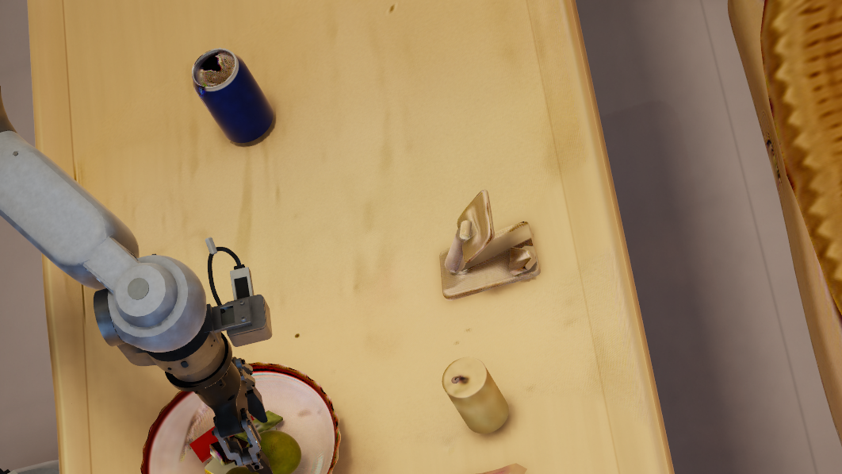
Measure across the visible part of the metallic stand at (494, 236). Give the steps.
Physical size ~ 10.7 cm
Opposite edges: (440, 252), (530, 226)
Size in pixels = sqrt((530 - 440)**2 + (252 - 226)**2) = 94 px
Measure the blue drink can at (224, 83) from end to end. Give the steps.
Physical size ~ 12.2 cm
Opposite edges: (204, 53), (259, 137)
Size in pixels = sqrt((259 - 204)**2 + (137 - 53)**2) = 100 px
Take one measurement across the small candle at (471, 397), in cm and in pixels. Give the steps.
Physical size ~ 4.9 cm
Opposite edges: (455, 407), (495, 383)
Size in pixels = sqrt((495 - 455)**2 + (407 - 383)**2) = 47 px
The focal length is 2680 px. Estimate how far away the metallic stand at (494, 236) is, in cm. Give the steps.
Depth = focal length * physical size / size in pixels = 2680 * 10.7 / 94 = 305.1 cm
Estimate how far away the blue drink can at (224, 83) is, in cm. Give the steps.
Depth = focal length * physical size / size in pixels = 2680 * 12.2 / 100 = 327.0 cm
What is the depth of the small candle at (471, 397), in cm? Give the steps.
Depth = focal length * physical size / size in pixels = 2680 * 4.9 / 47 = 279.4 cm
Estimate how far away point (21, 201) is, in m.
2.663
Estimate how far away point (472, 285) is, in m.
2.994
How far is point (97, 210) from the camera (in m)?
2.644
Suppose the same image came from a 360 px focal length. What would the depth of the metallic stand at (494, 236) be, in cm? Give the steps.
Depth = focal length * physical size / size in pixels = 360 * 10.7 / 94 = 41.0 cm
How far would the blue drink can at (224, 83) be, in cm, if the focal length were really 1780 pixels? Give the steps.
Depth = focal length * physical size / size in pixels = 1780 * 12.2 / 100 = 217.2 cm
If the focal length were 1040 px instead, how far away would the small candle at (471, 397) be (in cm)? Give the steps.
Depth = focal length * physical size / size in pixels = 1040 * 4.9 / 47 = 108.4 cm
